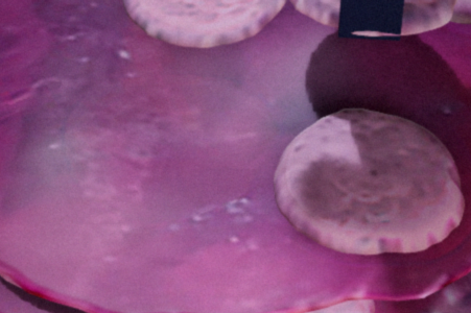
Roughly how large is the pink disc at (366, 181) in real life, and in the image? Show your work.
Real span ≈ 7.9 cm
Edge pixels: (273, 181), (460, 181)
Span in pixels = 460 - 273 = 187 px
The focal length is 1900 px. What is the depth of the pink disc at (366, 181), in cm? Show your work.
Distance from the camera = focal length * real span / span in pixels = 1900 * 7.9 / 187 = 80.3 cm
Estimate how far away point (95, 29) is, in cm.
87.9
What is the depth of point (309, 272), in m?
0.767
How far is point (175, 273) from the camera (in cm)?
76.8
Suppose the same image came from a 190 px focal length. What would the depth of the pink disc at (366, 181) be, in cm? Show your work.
Distance from the camera = focal length * real span / span in pixels = 190 * 7.9 / 187 = 8.0 cm
